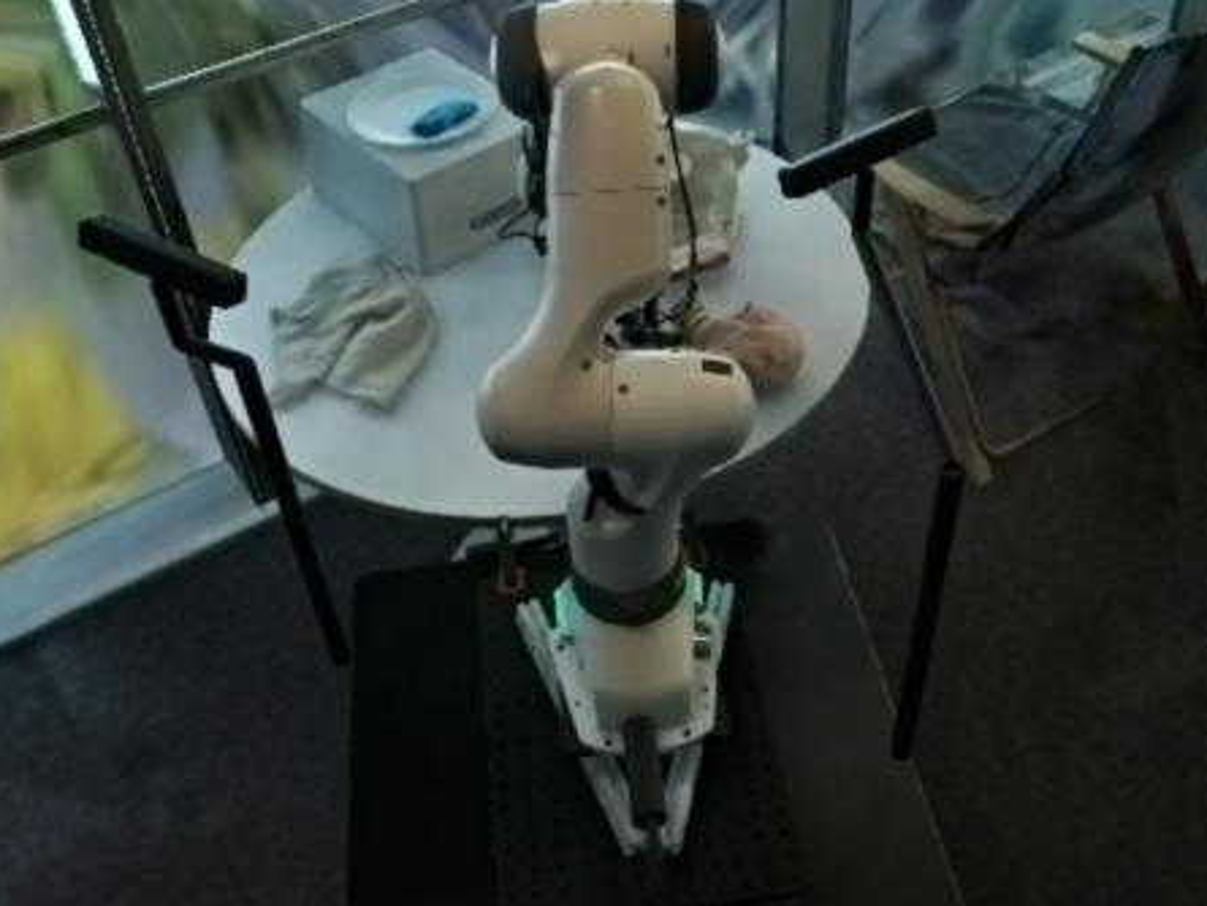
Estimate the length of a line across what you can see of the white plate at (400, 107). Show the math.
Actual size ≈ 23.6 cm
Edge pixels: (350, 108), (496, 108)
Size in pixels = 496 - 350 = 146 px
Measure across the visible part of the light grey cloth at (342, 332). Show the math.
Actual size ≈ 25.2 cm
Edge pixels: (273, 330), (439, 335)
Size in pixels = √((439 - 273)² + (335 - 330)²) = 166 px
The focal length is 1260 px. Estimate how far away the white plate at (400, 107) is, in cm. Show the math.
Distance from the camera = focal length · actual size / size in pixels = 1260 · 23.6 / 146 = 203.7 cm
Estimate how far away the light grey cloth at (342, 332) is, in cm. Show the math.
Distance from the camera = focal length · actual size / size in pixels = 1260 · 25.2 / 166 = 191.3 cm
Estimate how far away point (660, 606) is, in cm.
126.0
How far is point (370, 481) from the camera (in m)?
1.65
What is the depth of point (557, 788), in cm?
133.4
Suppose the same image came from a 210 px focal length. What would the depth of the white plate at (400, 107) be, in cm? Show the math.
Distance from the camera = focal length · actual size / size in pixels = 210 · 23.6 / 146 = 33.9 cm
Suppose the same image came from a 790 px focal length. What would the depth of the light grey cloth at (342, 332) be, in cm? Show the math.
Distance from the camera = focal length · actual size / size in pixels = 790 · 25.2 / 166 = 119.9 cm
